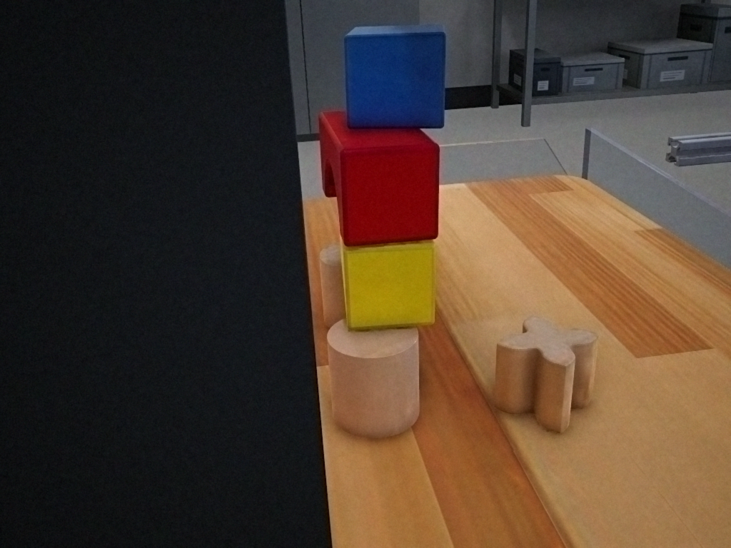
Operator: How far away from the viewer does the yellow block at (404, 285) sit?
Robot: 21.7 cm
Operator: How far away from the viewer does the blue cube at (402, 90) sit?
Robot: 21.5 cm
Operator: How far away from the viewer does the wooden cross block at (537, 371) sit?
Robot: 22.0 cm
Operator: How far away from the viewer does the red bridge block at (381, 198) sit?
Robot: 20.5 cm
Operator: How far away from the viewer does the wooden cylinder at (370, 367) sit?
Robot: 20.9 cm
Operator: How far away from the viewer does pixel (435, 368) sit?
Robot: 25.6 cm
Operator: what depth is pixel (691, 284) at
Robot: 30.9 cm
Operator: I'm checking: pixel (624, 404) further than 9 cm from the camera? (yes/no)
Robot: yes
